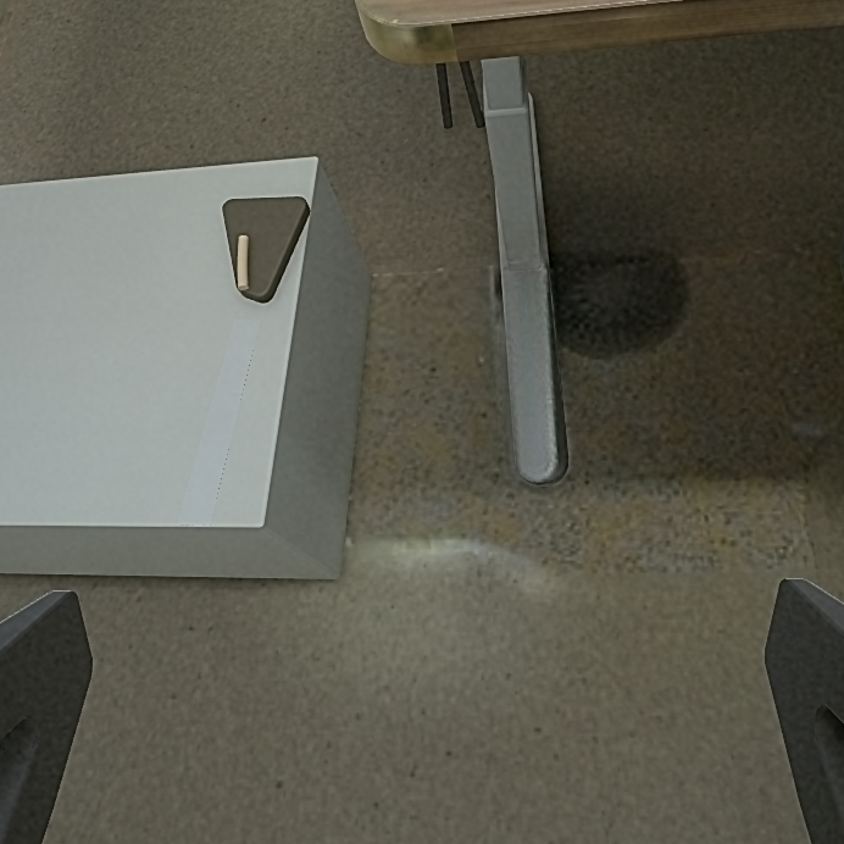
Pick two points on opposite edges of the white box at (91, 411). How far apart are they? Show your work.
Real size ≈ 50.9 cm
Edges: (89, 574), (96, 177)
Size in the image = √((96 - 89)² + (574 - 177)²) = 397 px
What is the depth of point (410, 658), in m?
1.078
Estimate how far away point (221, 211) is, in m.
1.040
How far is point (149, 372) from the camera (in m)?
0.956
